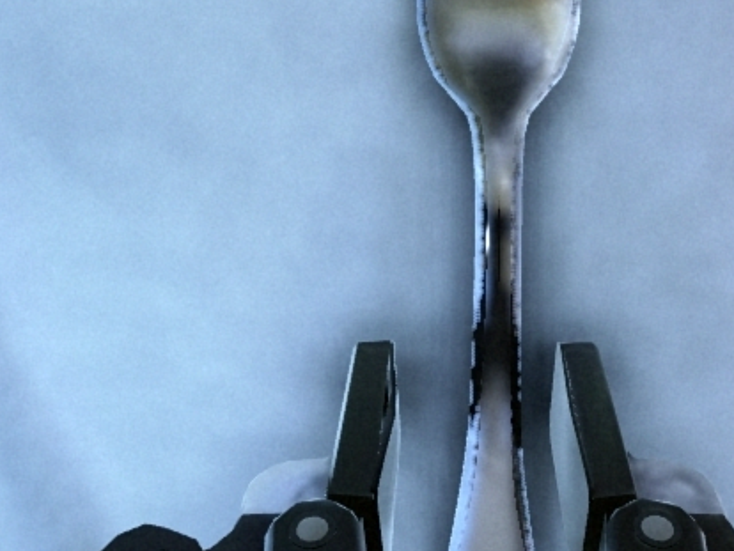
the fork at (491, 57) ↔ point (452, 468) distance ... 76 mm
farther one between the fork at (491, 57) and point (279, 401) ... Point (279, 401)
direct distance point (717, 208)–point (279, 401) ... 86 mm
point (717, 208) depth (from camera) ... 136 mm
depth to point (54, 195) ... 149 mm
